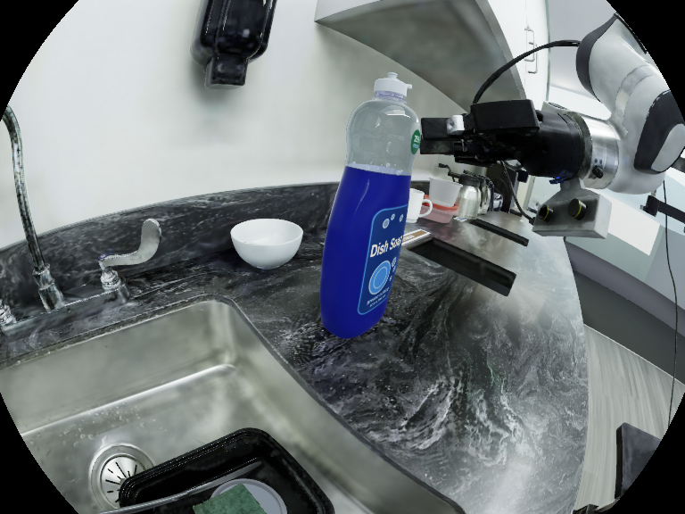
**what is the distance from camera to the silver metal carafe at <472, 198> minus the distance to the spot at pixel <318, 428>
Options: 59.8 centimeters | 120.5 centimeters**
59.8 centimeters

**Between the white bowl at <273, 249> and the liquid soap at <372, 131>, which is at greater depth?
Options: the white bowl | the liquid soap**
the white bowl

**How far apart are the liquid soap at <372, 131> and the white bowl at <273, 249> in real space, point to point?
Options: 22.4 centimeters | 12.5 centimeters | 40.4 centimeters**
22.4 centimeters

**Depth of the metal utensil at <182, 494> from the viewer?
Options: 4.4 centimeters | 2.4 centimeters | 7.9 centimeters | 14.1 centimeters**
14.1 centimeters

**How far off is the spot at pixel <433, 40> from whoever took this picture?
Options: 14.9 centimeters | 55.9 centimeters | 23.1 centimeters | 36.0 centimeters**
36.0 centimeters

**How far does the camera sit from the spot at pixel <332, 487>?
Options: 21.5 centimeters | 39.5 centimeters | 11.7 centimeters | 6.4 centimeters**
21.5 centimeters

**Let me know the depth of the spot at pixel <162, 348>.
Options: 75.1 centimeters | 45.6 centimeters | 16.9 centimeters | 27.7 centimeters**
27.7 centimeters

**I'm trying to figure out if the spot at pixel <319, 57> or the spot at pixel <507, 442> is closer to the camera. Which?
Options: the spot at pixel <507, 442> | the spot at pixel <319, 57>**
the spot at pixel <507, 442>

